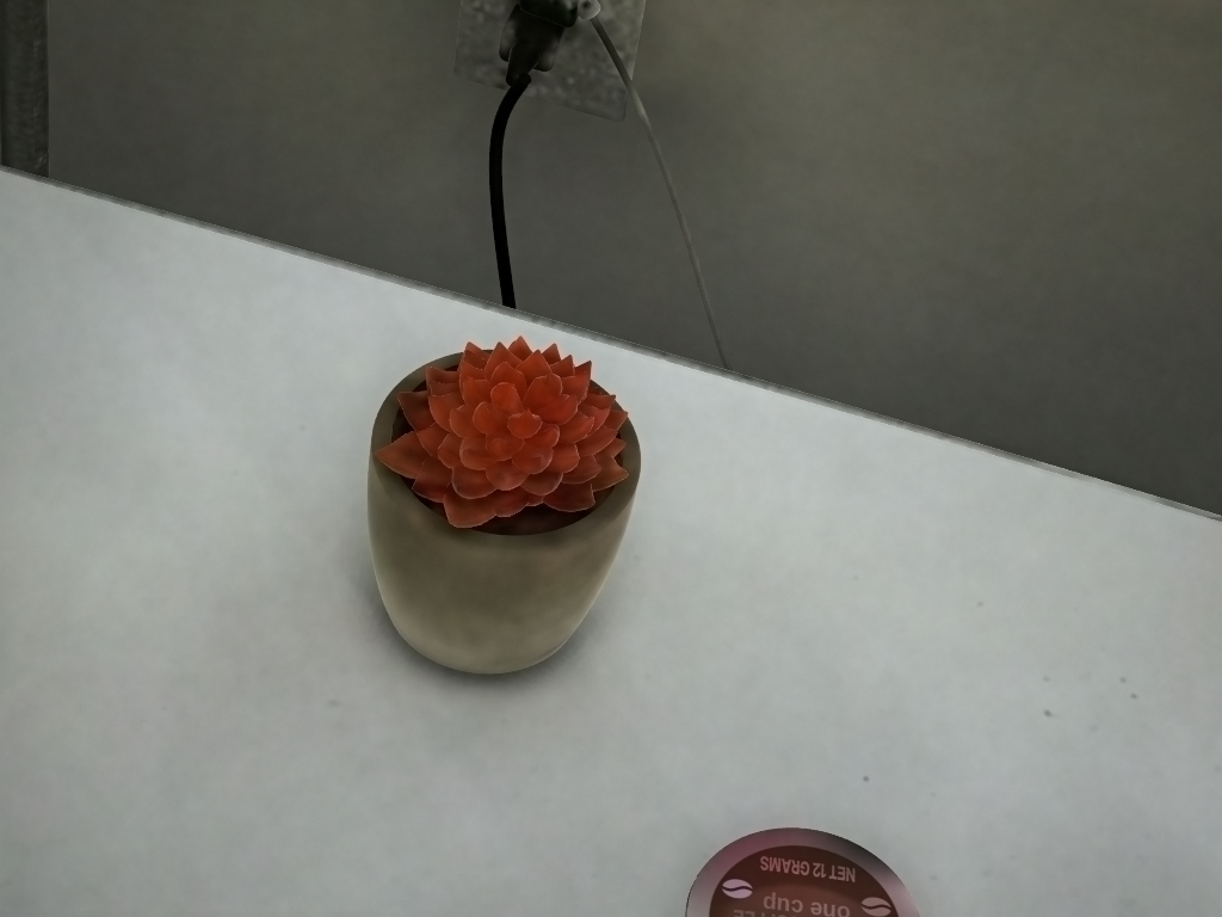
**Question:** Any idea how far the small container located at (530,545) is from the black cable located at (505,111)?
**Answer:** Approximately 57.3 centimeters

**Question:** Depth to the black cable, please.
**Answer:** Approximately 126.6 centimeters

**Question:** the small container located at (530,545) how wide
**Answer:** Approximately 6.0 centimeters

